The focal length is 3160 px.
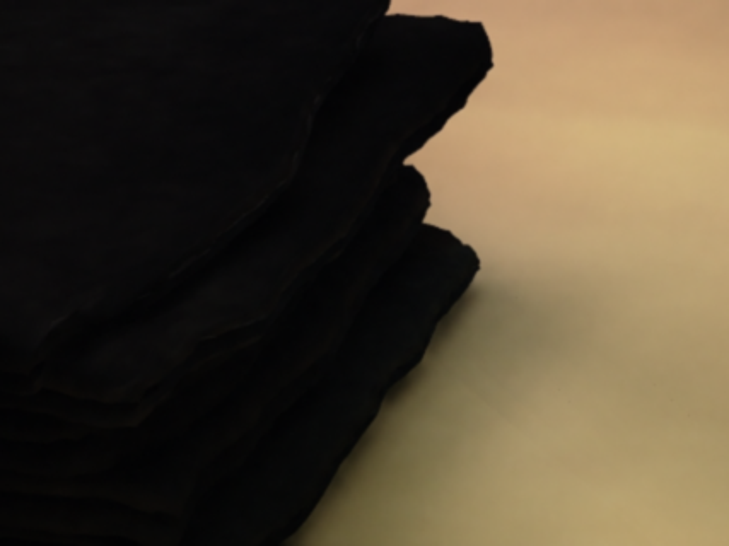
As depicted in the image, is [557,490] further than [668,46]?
No

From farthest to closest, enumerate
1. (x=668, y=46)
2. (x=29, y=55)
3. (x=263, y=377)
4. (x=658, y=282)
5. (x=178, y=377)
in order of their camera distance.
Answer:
(x=668, y=46) → (x=658, y=282) → (x=29, y=55) → (x=263, y=377) → (x=178, y=377)

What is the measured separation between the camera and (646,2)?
78.7 centimetres

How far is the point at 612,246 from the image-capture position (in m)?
0.620

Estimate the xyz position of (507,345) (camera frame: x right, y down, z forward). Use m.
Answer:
(0.026, 0.013, 0.570)

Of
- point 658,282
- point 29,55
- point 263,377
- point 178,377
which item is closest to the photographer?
point 178,377

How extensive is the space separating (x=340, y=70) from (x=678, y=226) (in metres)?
0.105

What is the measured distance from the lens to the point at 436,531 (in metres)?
0.496

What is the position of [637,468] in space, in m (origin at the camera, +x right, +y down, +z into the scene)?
(0.045, 0.032, 0.520)

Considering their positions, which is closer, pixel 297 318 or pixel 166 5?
pixel 297 318

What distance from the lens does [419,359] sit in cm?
55.5

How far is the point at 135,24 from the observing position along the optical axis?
57.1cm

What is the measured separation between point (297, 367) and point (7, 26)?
0.095 m

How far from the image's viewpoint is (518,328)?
57.8 cm

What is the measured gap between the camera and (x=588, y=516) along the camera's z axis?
50.3 centimetres

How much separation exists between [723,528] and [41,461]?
0.111 metres

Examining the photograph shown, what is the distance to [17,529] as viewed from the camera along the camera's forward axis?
0.478 metres

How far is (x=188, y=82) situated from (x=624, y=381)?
0.093 metres

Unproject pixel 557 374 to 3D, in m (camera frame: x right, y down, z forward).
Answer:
(0.034, 0.018, 0.558)

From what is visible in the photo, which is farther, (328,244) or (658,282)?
(658,282)

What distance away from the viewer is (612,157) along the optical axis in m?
0.672

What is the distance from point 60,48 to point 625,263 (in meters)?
0.123

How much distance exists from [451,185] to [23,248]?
193mm
